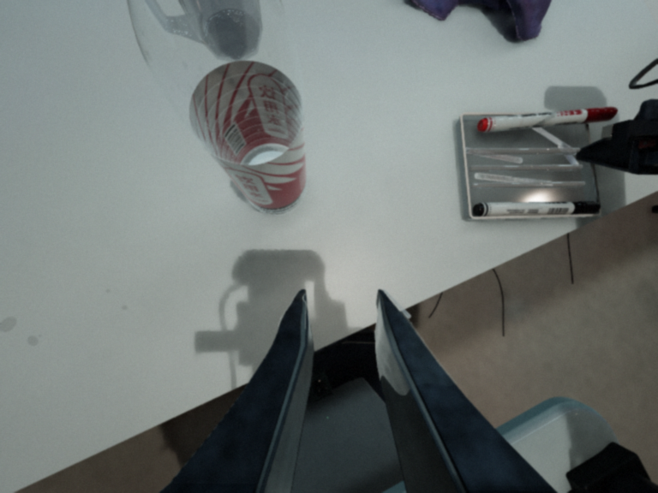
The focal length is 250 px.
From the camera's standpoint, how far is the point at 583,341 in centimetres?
105.1

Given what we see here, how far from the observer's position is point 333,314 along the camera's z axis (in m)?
0.26

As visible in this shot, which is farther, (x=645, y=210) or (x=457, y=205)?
(x=645, y=210)

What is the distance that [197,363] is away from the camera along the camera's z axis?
242 millimetres

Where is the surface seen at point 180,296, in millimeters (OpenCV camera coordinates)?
(-149, 50, 247)

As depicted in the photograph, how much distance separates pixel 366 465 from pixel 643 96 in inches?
28.21

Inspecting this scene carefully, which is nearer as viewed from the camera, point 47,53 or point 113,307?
point 113,307

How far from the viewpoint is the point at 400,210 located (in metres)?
0.27

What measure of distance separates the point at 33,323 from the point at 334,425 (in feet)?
2.07

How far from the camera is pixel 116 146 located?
0.26m

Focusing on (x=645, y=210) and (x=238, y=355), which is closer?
(x=238, y=355)

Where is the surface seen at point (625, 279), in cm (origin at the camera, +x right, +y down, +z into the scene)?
(131.9, 14.7, 109.7)

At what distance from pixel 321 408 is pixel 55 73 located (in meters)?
0.86

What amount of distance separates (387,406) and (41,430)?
337 mm

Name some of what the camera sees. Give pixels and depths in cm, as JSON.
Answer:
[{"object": "red marker", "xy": [547, 121], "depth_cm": 27.2}, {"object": "black-capped marker", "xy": [571, 209], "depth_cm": 26.7}, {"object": "water bottle", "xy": [231, 84], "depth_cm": 8.6}]

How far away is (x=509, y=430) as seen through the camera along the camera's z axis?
269mm

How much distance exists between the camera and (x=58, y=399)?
0.23 metres

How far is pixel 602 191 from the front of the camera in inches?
11.62
